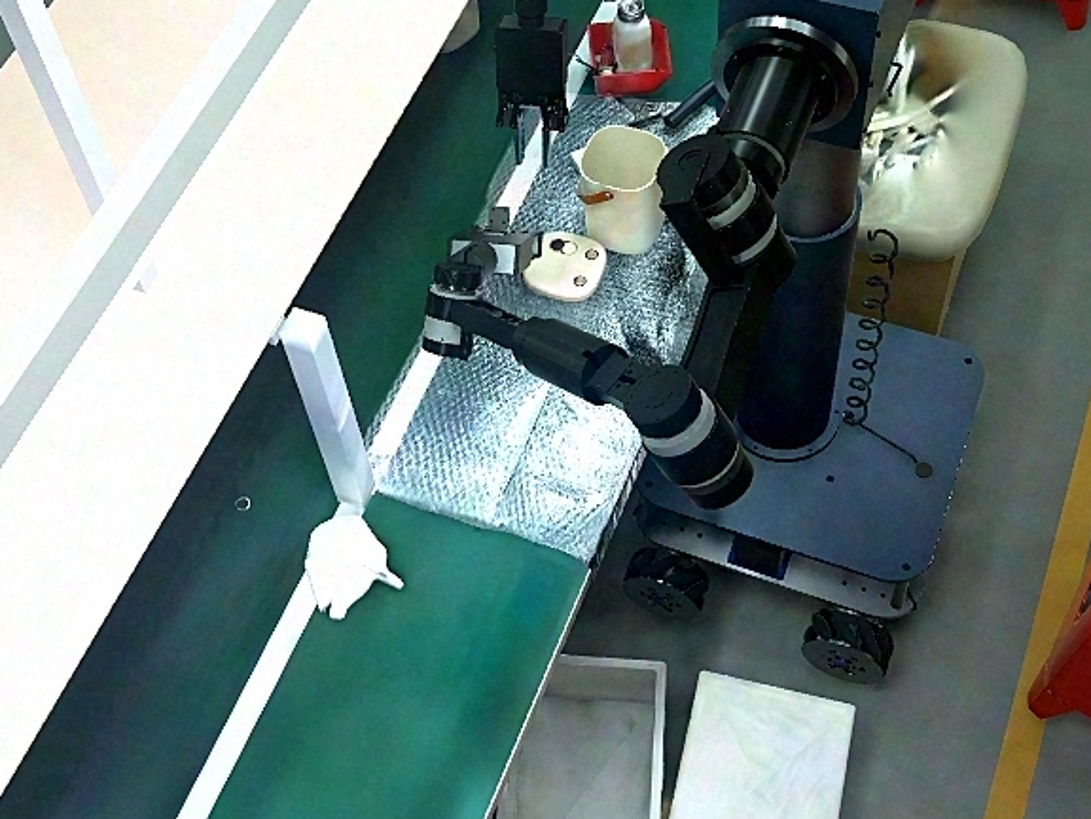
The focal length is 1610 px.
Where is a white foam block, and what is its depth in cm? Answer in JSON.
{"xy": [771, 785], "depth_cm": 249.9}
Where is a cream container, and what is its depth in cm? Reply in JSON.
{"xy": [624, 160], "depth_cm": 233.8}
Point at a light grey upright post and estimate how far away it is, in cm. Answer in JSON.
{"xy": [332, 397], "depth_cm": 193.4}
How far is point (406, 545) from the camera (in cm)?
211.1
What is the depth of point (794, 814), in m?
2.47
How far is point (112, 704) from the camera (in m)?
2.04
